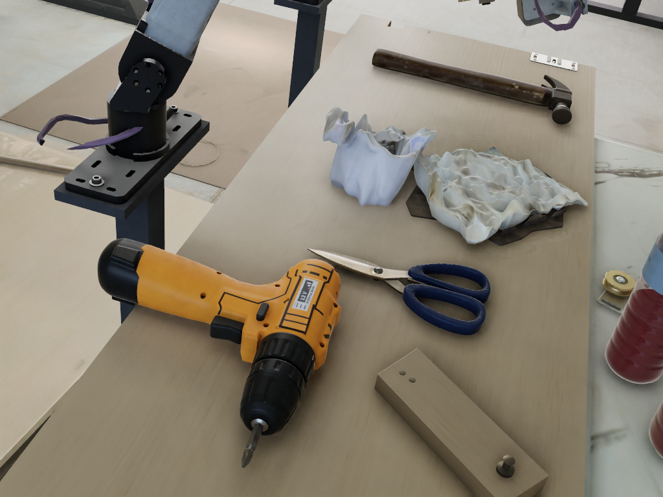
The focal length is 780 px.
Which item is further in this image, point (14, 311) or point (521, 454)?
point (14, 311)

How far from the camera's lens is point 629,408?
2.235ft

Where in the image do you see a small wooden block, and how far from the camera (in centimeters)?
(424, 413), 59.9 centimeters

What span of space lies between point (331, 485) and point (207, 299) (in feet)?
0.601

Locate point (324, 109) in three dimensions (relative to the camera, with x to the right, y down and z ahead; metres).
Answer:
(-0.010, -0.182, 1.016)

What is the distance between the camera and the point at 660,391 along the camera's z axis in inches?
27.65

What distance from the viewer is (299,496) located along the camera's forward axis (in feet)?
1.795

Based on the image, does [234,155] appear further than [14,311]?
Yes

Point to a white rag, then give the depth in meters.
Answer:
[482, 208], 0.842 meters

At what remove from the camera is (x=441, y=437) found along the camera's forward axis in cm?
58.3

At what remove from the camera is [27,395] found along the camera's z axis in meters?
1.474

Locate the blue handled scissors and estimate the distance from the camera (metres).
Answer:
[423, 287], 0.728 metres

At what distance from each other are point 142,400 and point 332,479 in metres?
0.158

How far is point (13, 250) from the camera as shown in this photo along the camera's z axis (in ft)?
5.902

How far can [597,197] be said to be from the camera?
96.1 centimetres

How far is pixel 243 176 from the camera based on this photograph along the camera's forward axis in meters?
0.863

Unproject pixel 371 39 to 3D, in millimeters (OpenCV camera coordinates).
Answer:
(62, -328, 1223)

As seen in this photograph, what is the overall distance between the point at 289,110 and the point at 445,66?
262 mm

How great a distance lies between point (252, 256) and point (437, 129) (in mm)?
372

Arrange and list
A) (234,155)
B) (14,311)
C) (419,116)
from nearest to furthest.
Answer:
(419,116) < (14,311) < (234,155)
